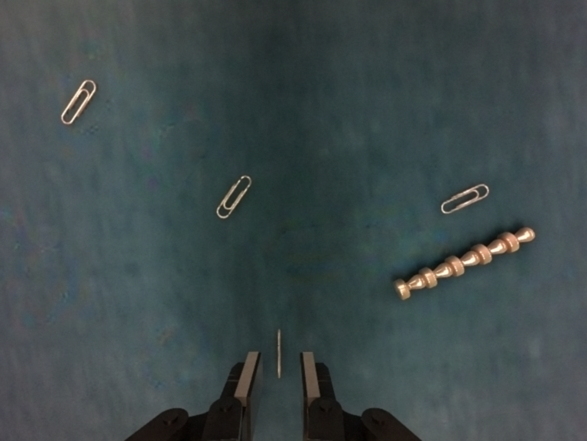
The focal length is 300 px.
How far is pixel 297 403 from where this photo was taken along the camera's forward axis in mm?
179

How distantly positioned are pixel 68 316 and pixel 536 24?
0.313m

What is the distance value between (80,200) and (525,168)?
10.02 inches

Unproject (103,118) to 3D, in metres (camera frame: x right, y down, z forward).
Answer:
(-0.107, -0.057, 0.166)

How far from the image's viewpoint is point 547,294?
173mm

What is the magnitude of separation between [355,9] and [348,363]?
0.201 metres

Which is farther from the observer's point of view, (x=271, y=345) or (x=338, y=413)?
(x=271, y=345)

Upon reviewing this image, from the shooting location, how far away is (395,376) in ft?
0.583

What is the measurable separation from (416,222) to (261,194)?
9.1 cm

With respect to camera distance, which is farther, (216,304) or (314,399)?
(216,304)

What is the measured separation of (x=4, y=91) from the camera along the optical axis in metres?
0.165

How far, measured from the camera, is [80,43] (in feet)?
0.535

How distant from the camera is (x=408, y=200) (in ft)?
0.555

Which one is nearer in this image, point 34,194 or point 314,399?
point 314,399

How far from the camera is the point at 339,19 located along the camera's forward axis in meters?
0.161

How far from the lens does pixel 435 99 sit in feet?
0.540

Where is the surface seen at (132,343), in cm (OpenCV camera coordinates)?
(-9.6, 7.3, 17.7)
